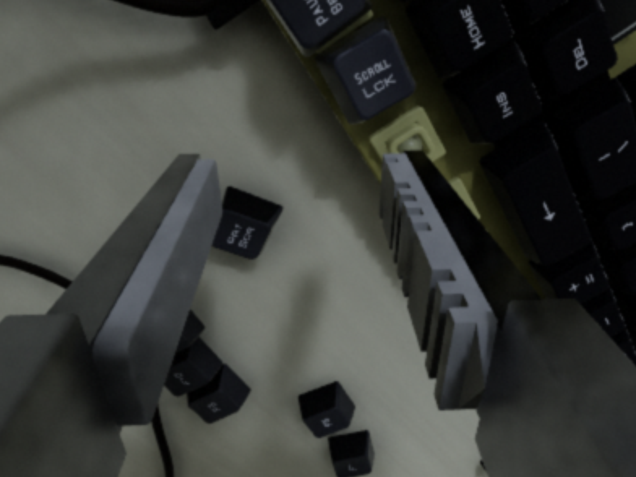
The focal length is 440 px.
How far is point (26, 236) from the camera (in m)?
0.136
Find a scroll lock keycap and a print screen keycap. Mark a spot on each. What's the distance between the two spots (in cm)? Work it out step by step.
Scroll lock keycap: at (378, 85), depth ≈ 9.4 cm
Print screen keycap: at (252, 214), depth ≈ 12.7 cm
Gap in the image plane ≈ 4.3 cm
Depth gap = 12.7 − 9.4 = 3.3 cm
Distance = √(gap in the image plane² + depth gap²) = √(4.3² + 3.3²) = 5.4 cm
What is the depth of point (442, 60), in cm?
9.4
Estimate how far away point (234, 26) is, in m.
0.111
